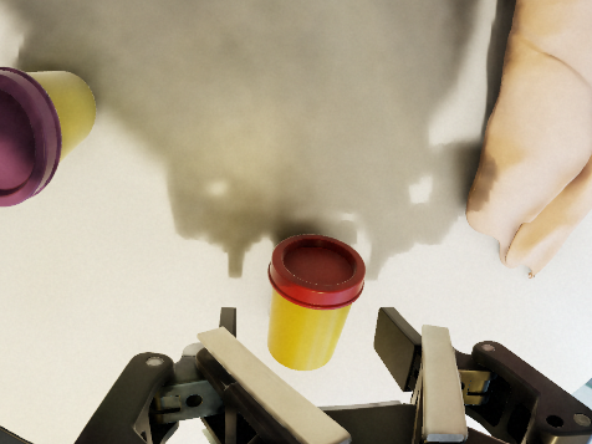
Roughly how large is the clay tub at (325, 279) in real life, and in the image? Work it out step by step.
True span ≈ 6.6 cm
Opposite edges: (316, 235), (316, 369)
Span in the image = 369 − 235 = 134 px
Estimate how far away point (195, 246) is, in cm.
18.6
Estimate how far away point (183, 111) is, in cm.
15.6
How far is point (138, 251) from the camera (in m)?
0.187
